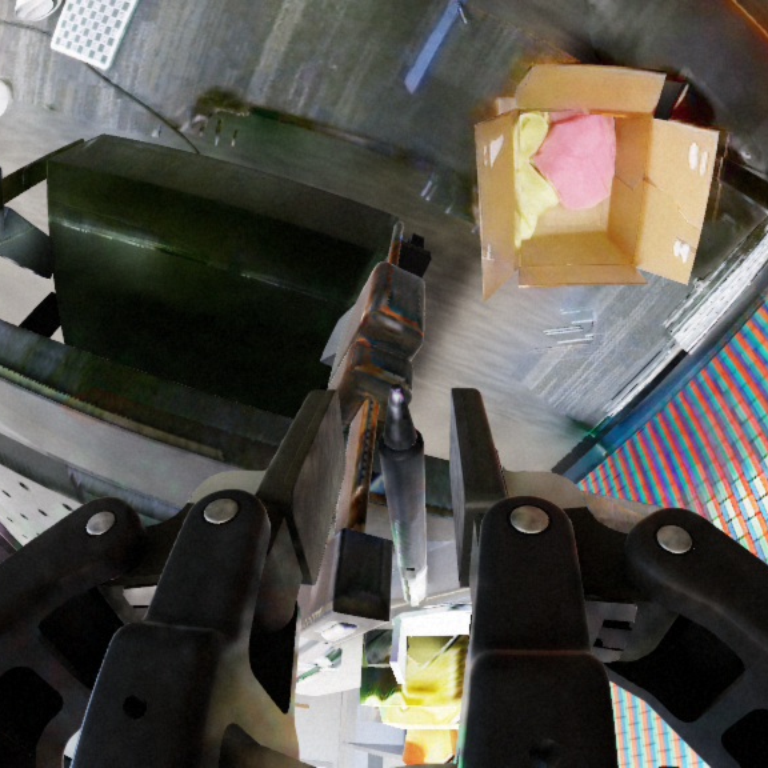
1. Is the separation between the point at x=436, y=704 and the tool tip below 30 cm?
yes
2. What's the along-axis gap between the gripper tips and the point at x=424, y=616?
about 0.048 m
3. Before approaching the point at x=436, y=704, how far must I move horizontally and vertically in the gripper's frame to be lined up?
0.011 m right, then 0.219 m down
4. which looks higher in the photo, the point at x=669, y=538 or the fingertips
the fingertips
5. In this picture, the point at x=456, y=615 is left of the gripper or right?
right
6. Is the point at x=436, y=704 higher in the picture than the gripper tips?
no
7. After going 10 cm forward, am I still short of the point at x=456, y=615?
no
